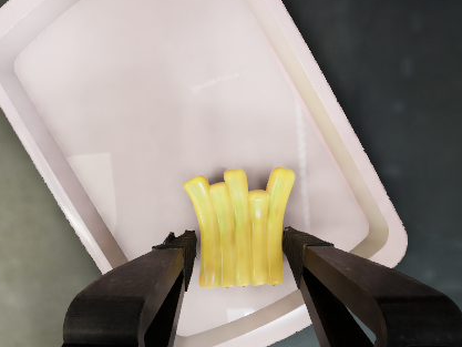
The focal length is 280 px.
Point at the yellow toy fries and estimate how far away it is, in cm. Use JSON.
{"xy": [231, 215], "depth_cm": 14.1}
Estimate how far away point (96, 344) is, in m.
0.071
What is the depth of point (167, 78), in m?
0.150
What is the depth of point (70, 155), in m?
0.155
